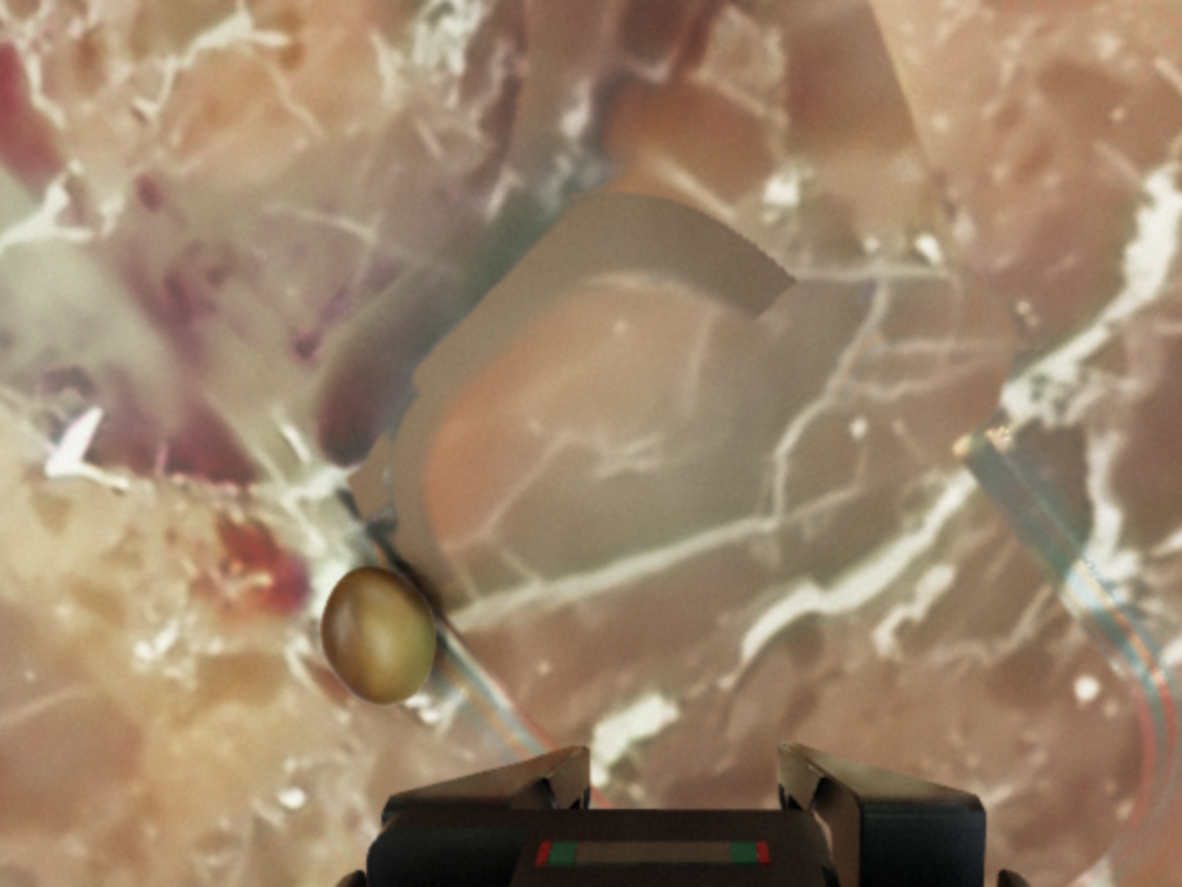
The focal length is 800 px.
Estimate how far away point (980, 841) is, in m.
0.128
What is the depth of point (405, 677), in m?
0.249
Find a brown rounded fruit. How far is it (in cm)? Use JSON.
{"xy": [380, 612], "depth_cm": 24.5}
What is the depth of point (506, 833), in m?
0.122
